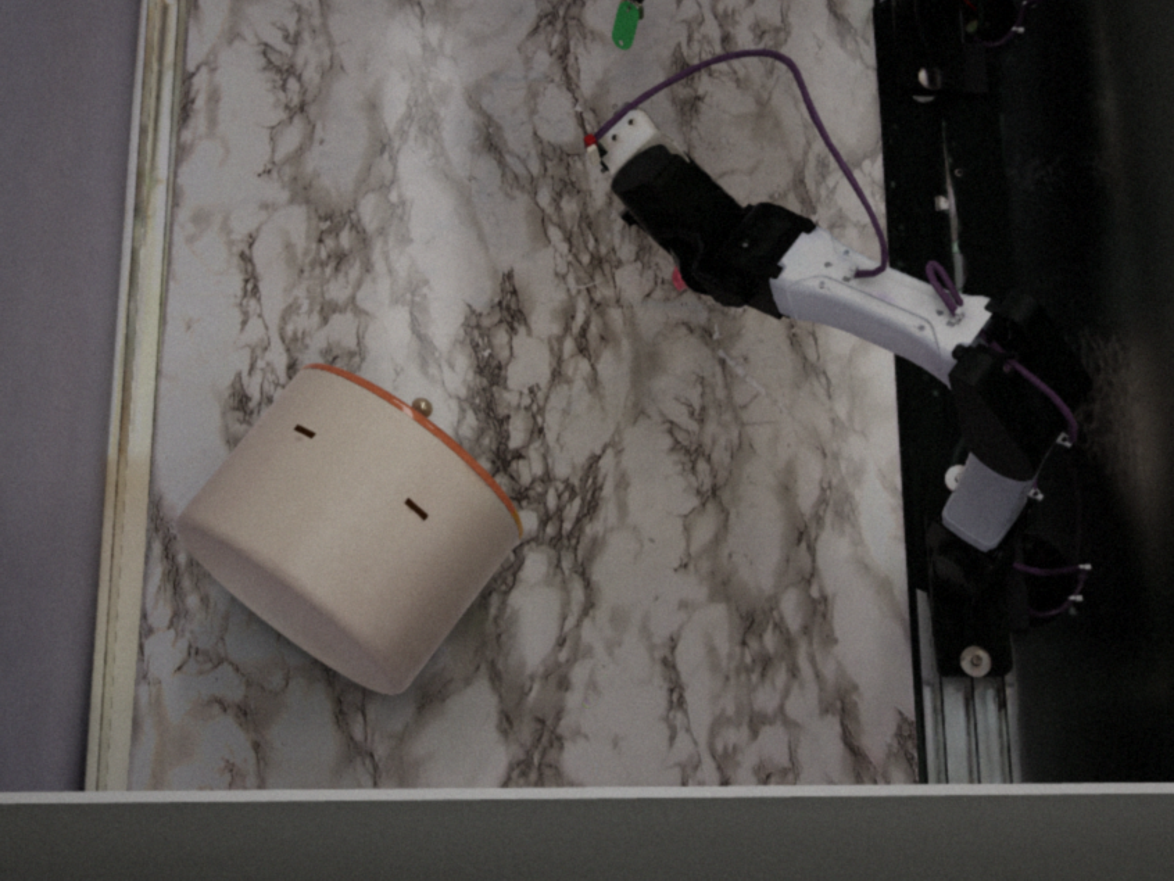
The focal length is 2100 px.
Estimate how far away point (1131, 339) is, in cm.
209.9
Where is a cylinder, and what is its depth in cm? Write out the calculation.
Position in the image: (364, 594)
Edge pixels: (249, 430), (465, 610)
Apparent size = √((465 − 249)² + (610 − 430)²) = 281 px
True size ≈ 23.5 cm
Depth = focal length × true size / apparent size = 2100 × 23.5 / 281 = 175.6 cm
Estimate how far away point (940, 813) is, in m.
1.067
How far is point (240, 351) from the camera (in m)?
1.989
